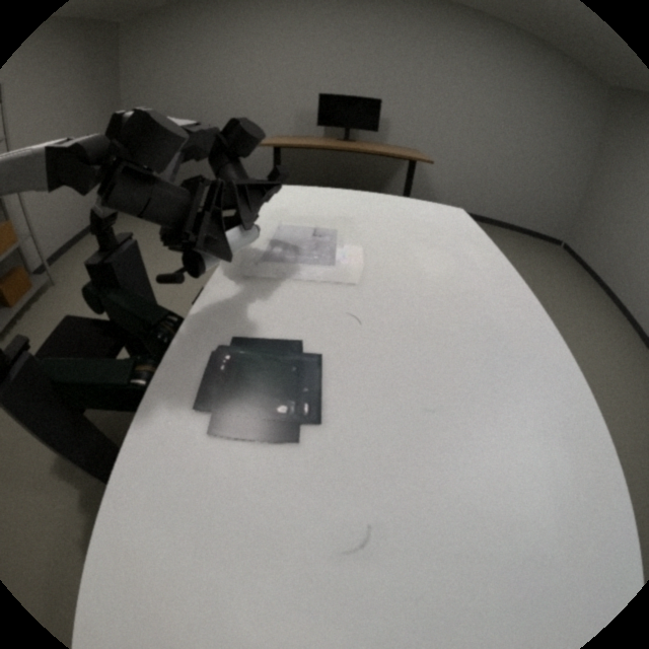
Measured from the camera, the dark cross-shaped sheet at (253, 404) is 31.0 cm away.
The photo places the air pump at (190, 259) at a depth of 35.1 cm.
Between the clear plastic sheet at (301, 237) and the surface at (565, 488), the one that comes first in depth is the surface at (565, 488).
The surface at (565, 488) lies at a distance from the air pump at (190, 259) of about 58.6 cm.
Measured from the camera, the surface at (344, 617) is 15.2 cm away.
By my estimate, the surface at (280, 378) is 33.9 cm from the camera.
